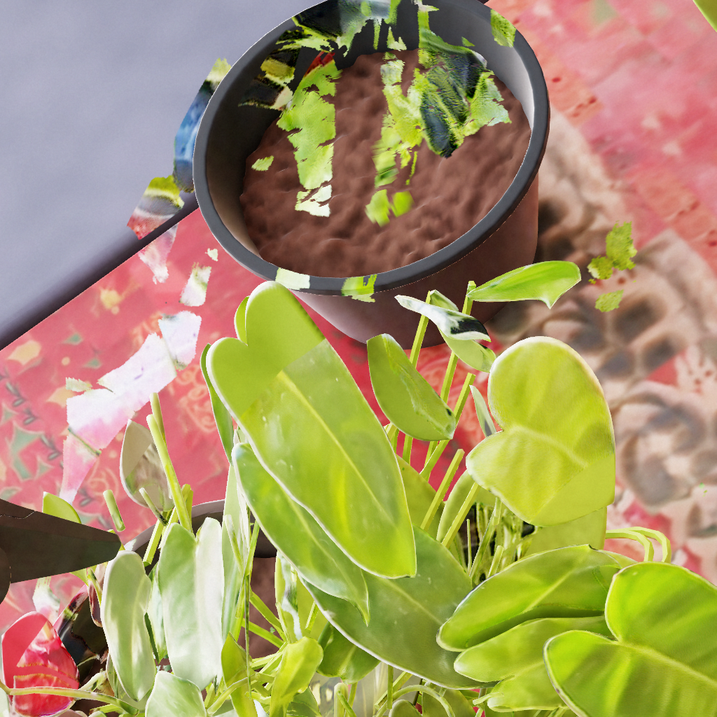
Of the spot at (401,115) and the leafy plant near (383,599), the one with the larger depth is the spot at (401,115).
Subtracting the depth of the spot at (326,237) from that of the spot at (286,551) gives -355 mm.
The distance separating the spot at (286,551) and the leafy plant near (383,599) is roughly 39 mm.
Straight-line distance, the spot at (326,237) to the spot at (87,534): 353 mm.
